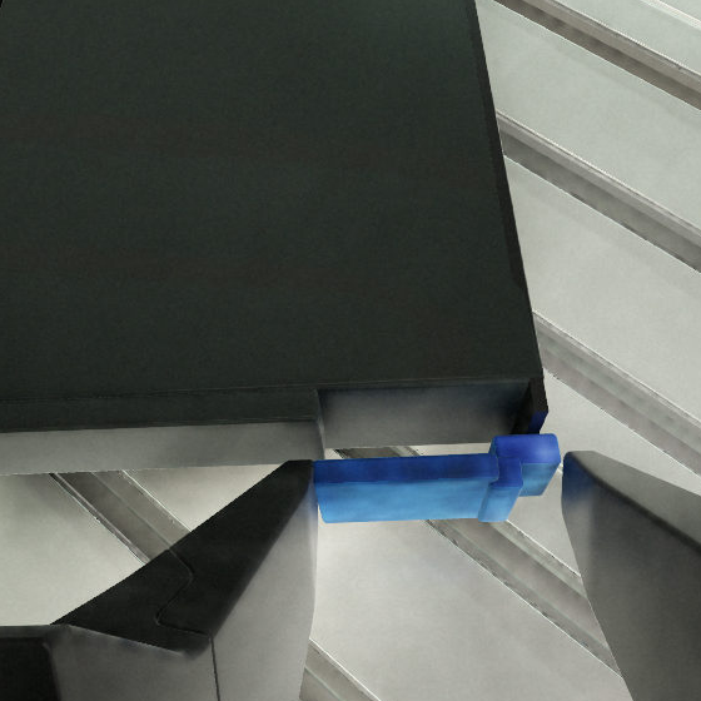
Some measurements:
What's the distance to the spot at pixel (262,119) from the camera position? Use a full sentence.
=> The spot at pixel (262,119) is at a depth of 13.3 cm.
What's the distance to the spot at pixel (348,517) from the camera position? Use a full sentence.
=> The spot at pixel (348,517) is at a depth of 11.7 cm.
What's the distance to the spot at pixel (513,691) from the camera position? Use a full sentence.
=> The spot at pixel (513,691) is at a depth of 12.8 cm.
